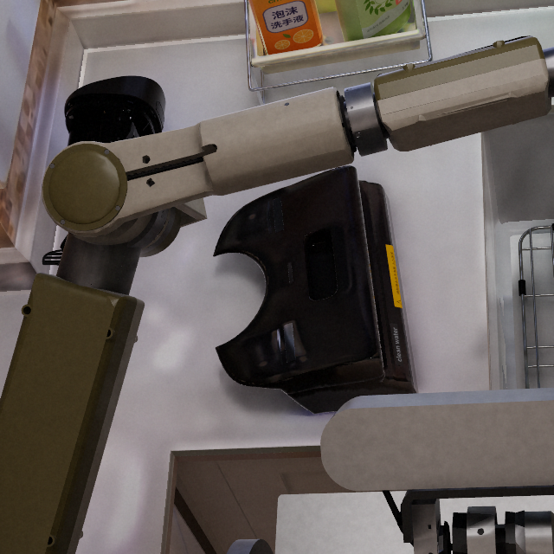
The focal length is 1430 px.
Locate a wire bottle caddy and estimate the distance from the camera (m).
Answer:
(249, 69), 1.667 m

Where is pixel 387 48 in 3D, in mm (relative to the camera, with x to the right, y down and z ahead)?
(129, -269, 1676)

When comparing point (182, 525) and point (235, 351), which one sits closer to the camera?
point (235, 351)

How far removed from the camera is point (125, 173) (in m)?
0.980

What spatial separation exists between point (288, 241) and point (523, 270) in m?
0.425

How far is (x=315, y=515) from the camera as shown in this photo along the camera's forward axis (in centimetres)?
88.2

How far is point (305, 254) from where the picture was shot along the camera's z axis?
1558mm

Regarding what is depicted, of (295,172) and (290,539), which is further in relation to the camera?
(295,172)

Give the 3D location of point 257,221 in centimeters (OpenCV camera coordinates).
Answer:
(-2.2, -6.2, 159.1)

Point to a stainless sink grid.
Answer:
(522, 288)

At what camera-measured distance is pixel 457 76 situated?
92.7cm

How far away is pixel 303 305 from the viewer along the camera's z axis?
59.38 inches

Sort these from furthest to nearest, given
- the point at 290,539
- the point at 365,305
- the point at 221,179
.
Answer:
the point at 365,305
the point at 221,179
the point at 290,539

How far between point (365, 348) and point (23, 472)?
52.7 cm

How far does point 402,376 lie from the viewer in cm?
149.0

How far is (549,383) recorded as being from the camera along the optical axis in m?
1.759

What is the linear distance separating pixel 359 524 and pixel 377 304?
67.2cm

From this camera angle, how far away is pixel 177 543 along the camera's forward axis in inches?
63.12

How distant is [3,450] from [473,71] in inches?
16.57
